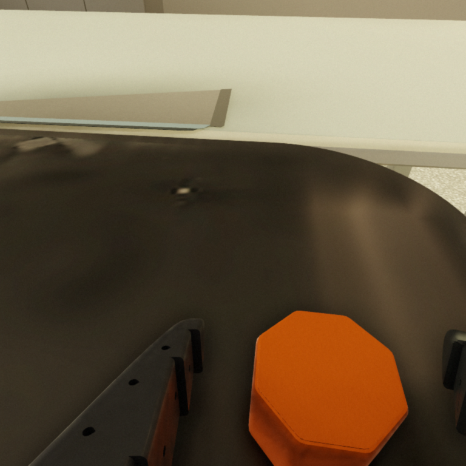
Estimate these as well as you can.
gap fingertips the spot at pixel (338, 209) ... 88 millimeters
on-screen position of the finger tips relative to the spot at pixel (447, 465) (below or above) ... above
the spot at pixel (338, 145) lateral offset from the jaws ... right by 62 millimeters
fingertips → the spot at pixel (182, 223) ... 71 millimeters
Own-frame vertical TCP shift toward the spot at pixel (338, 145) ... up
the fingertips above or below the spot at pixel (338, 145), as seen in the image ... below
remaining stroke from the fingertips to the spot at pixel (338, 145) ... 153 millimeters
